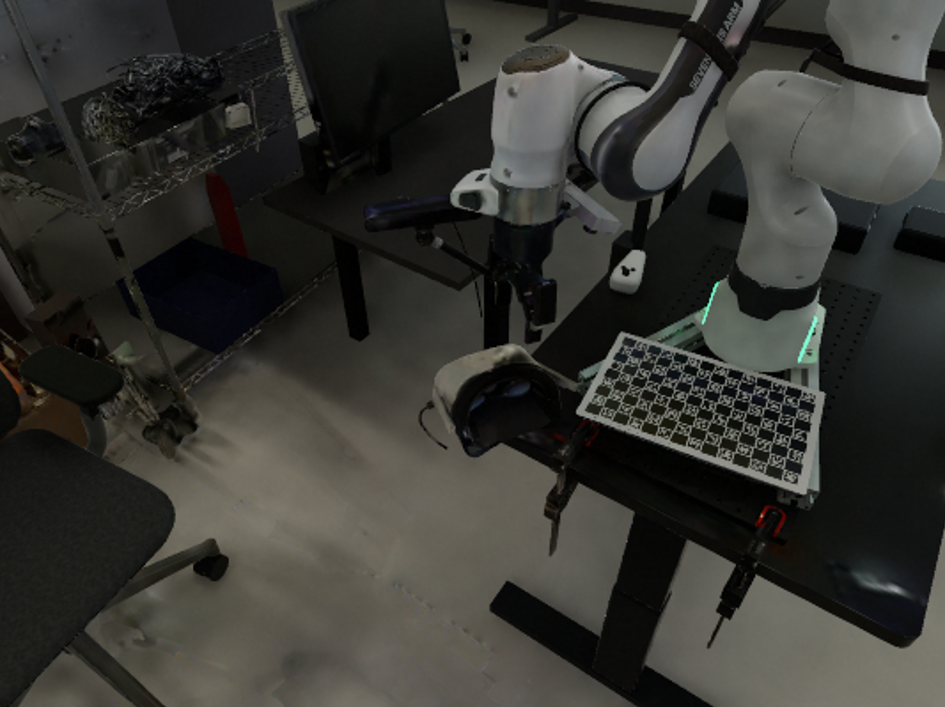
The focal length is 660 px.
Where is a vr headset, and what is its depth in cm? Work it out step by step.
Pixel: (504, 399)
Opposite edges: (488, 349), (522, 434)
Apparent span = sqrt((522 - 488)^2 + (434 - 349)^2) = 92 px
Actual span ≈ 13.5 cm
Depth = focal length * actual span / apparent span = 660 * 13.5 / 92 = 96.8 cm
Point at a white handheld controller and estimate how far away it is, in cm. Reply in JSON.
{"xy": [624, 271], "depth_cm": 119.9}
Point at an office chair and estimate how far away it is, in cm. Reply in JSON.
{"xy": [84, 532], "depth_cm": 123.3}
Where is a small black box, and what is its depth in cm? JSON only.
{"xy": [922, 238], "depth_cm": 125.7}
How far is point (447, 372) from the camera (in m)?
0.95
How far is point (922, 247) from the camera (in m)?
1.27
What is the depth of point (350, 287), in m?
2.13
